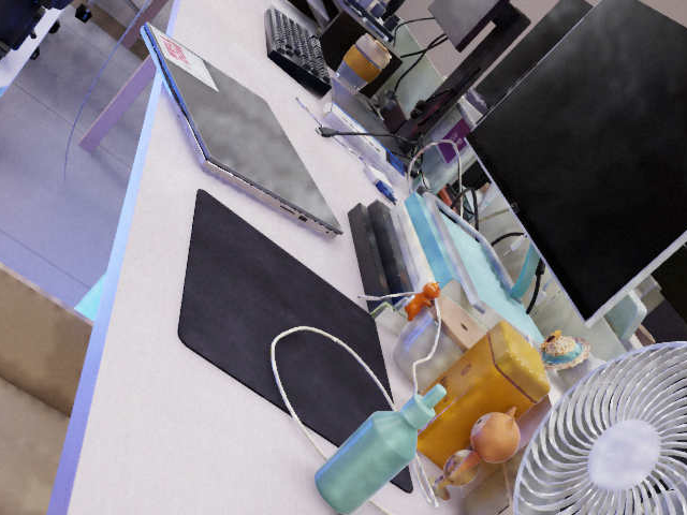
closer one? the black desk mat seen at (264, 280) / the black keyboard seen at (292, 45)
The black desk mat.
Tell which is farther away: the green bottle seen at (373, 455) or the gray laptop seen at (202, 96).
It would be the gray laptop.
Hey, which is nearer the camera, pixel (468, 290) or pixel (553, 134)?
It's pixel (468, 290).
Distance of the black monitor seen at (601, 191) from camera < 200 centimeters?
Yep
Based on this photo, what's the distance between pixel (542, 226) and the black monitor seen at (601, 191)? (Unit: cm)
~8 centimeters
How far from the camera would you say pixel (542, 226) is? (Unit: cm)
Its depth is about 109 centimeters.
